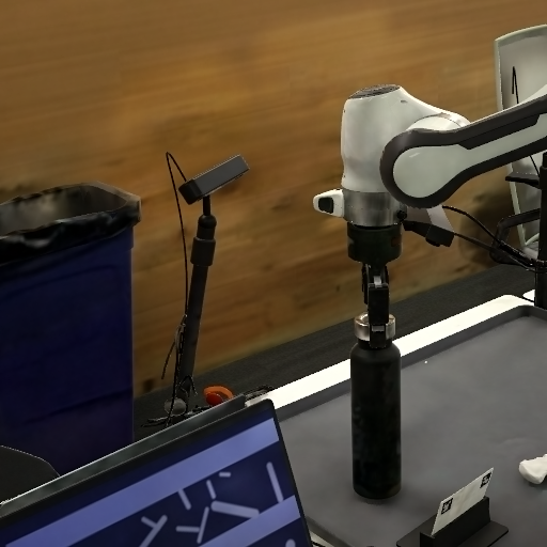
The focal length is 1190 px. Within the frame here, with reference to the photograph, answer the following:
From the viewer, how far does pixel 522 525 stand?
1658 mm

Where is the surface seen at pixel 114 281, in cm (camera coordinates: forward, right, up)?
(311.1, -41.5, -2.1)

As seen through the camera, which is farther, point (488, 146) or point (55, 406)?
point (55, 406)

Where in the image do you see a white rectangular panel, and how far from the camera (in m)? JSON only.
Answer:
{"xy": [465, 500], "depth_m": 1.602}

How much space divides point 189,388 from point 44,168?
5.047ft

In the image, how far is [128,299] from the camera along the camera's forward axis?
3.162m

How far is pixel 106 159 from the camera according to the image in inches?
133.81

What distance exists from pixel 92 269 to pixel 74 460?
544 mm

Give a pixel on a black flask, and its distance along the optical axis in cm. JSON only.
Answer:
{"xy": [385, 472], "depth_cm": 170.6}

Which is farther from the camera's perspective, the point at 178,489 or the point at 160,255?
the point at 160,255

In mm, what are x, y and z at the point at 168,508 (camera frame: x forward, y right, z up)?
(1377, -122, -271)

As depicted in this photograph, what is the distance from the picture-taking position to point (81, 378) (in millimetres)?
3143

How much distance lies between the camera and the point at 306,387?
81.72 inches

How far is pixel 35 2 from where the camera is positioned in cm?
313.5

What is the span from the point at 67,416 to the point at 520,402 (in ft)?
4.975

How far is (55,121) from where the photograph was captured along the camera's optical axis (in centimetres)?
326.5

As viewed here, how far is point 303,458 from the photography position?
6.058 ft

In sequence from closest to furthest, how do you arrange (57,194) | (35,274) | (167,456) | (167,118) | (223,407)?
(167,456), (223,407), (35,274), (57,194), (167,118)

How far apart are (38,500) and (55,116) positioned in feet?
6.956
